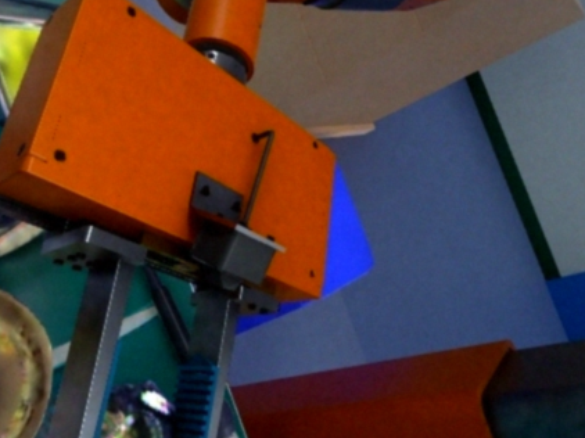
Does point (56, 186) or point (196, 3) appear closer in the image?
point (56, 186)

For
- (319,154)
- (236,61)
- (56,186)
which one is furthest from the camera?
(319,154)

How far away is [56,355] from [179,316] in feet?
0.30

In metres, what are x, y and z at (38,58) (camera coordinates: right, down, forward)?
(-0.104, -0.065, 0.209)

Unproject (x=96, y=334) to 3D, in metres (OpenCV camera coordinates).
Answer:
(-0.072, 0.043, 0.190)

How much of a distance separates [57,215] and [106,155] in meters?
0.03

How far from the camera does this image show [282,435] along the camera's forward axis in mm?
540

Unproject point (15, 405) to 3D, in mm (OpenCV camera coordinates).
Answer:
(-131, 89, 243)

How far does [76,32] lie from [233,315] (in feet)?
0.43

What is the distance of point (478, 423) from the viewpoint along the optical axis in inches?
16.59

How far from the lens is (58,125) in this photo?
17.9 cm

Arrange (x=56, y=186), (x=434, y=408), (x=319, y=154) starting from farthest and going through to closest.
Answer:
(x=434, y=408), (x=319, y=154), (x=56, y=186)

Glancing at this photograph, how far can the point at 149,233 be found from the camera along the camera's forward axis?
204 millimetres

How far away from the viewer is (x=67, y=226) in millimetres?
199

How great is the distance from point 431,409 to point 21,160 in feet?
1.27

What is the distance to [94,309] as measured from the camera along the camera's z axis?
19.7cm

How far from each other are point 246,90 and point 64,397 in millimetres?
157

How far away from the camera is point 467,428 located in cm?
42.7

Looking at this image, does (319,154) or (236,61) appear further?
(319,154)

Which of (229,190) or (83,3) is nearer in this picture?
(83,3)

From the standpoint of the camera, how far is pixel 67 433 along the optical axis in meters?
0.18

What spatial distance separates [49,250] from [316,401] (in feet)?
1.34

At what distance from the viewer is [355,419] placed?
0.49m
